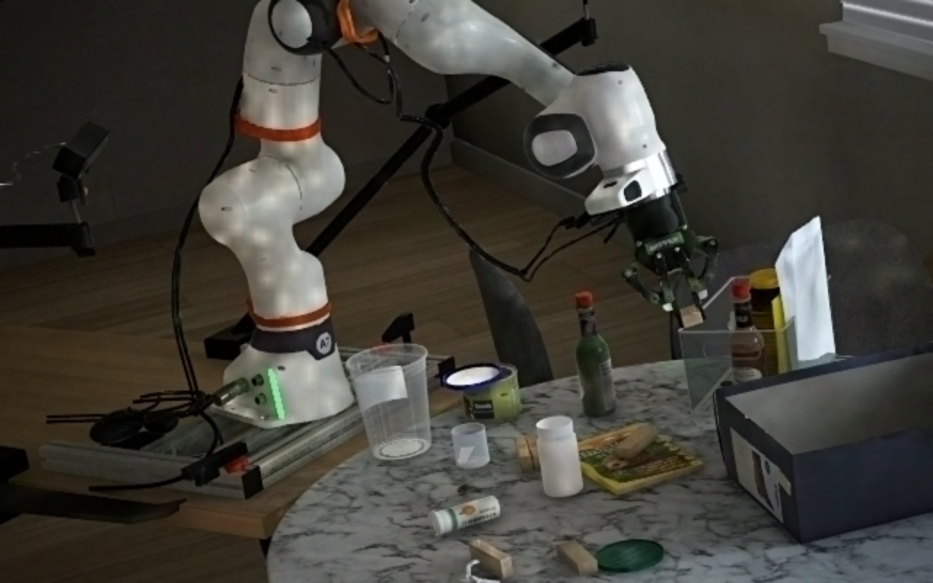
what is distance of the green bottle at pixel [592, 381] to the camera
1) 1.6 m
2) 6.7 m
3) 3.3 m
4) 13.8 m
3
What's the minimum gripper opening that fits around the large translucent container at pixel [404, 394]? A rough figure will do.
0.1 m
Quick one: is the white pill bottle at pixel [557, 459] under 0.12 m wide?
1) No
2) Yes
2
